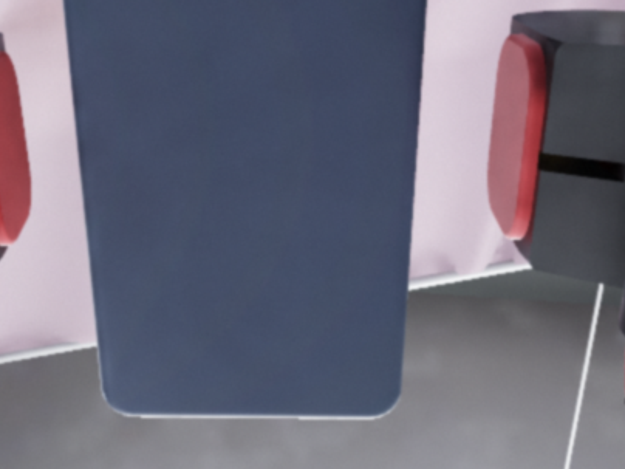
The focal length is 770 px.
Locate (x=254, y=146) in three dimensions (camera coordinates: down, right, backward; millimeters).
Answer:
(-19, -13, -164)

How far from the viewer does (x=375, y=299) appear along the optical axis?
178 mm

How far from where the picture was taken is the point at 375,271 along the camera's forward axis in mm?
175

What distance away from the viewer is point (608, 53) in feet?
0.397

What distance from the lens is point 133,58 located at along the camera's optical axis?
0.156 metres

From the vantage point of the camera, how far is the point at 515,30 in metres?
0.152

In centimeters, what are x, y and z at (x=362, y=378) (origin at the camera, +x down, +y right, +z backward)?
(3.4, 1.1, -18.5)

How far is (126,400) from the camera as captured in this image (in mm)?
184

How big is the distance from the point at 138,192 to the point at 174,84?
0.98 inches

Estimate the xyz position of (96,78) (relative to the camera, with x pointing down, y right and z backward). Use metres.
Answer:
(-0.032, -0.045, -0.157)

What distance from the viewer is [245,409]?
0.186 m

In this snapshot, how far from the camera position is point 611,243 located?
0.129 meters

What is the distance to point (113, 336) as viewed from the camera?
17.8 centimetres
